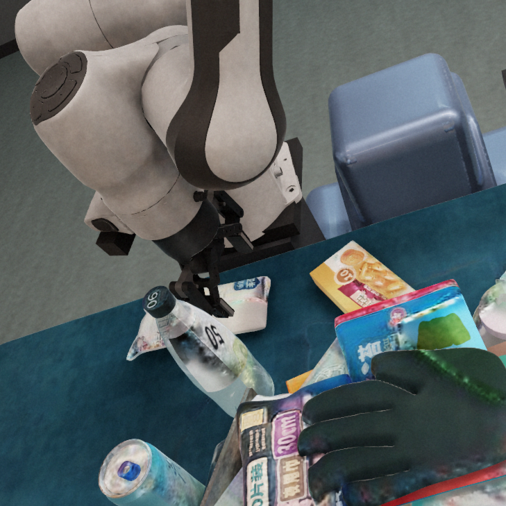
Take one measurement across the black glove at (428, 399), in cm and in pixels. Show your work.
Actual span: about 12.1 cm
Edges: (411, 349), (456, 477)
Span in the image = sqrt((456 - 411)^2 + (477 - 349)^2) = 136 px
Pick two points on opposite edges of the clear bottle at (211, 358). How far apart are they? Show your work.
Actual span: about 6.5 cm
Edges: (190, 378), (237, 336)
Span in the image = sqrt((237 - 190)^2 + (378 - 336)^2) = 63 px
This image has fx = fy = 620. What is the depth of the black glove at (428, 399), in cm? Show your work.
Depth = focal length * actual span / span in the image = 620 * 12.1 / 136 = 55.2 cm
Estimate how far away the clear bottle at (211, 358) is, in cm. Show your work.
Depth = focal length * actual span / span in the image = 620 * 6.5 / 63 = 64.0 cm
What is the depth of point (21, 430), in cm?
85.7
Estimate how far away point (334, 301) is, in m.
0.780
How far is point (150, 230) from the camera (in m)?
0.618
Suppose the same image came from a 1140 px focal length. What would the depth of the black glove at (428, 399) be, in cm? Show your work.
Depth = focal length * actual span / span in the image = 1140 * 12.1 / 136 = 101.4 cm
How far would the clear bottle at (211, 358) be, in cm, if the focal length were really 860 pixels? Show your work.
Depth = focal length * actual span / span in the image = 860 * 6.5 / 63 = 88.7 cm
